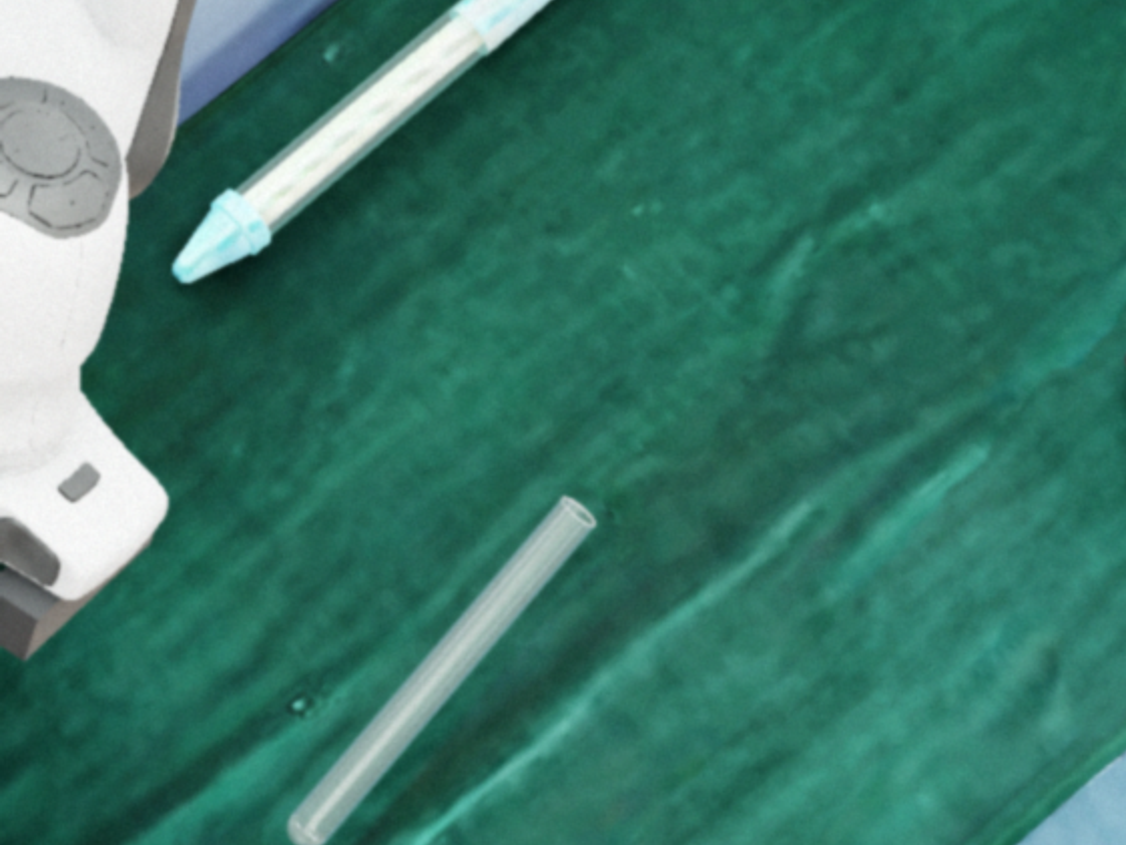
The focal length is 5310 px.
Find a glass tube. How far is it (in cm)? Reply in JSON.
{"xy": [504, 591], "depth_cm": 233.8}
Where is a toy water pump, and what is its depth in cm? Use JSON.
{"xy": [267, 209], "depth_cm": 238.7}
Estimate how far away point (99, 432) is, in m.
2.12
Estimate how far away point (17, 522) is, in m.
2.08
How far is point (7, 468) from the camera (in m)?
2.08
